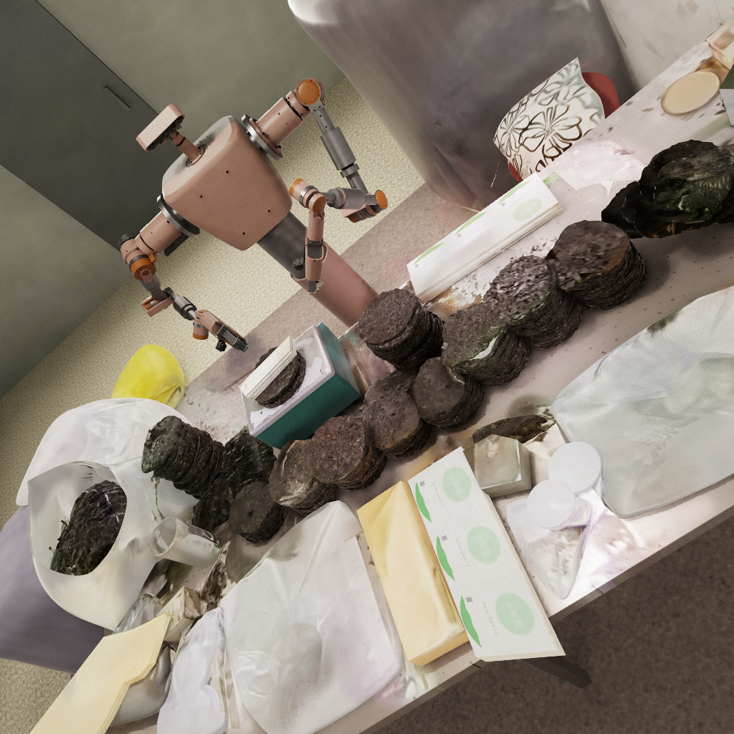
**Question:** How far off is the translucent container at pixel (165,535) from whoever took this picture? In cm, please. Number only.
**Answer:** 215

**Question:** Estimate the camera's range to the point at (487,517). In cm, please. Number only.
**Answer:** 159

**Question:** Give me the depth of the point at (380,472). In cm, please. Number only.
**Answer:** 192

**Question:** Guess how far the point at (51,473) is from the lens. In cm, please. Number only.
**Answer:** 242

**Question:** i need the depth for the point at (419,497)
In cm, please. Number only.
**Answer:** 174

